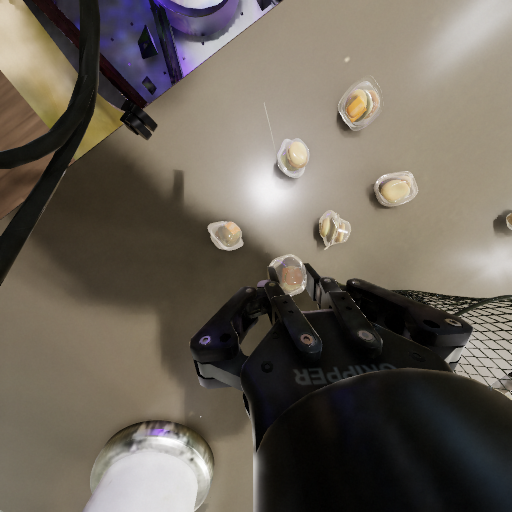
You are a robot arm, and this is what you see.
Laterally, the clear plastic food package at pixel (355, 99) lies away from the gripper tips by 7.3 cm right.
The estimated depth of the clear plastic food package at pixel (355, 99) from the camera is 16.8 cm.
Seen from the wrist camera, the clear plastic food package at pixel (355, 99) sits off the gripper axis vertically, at 17.5 cm up.
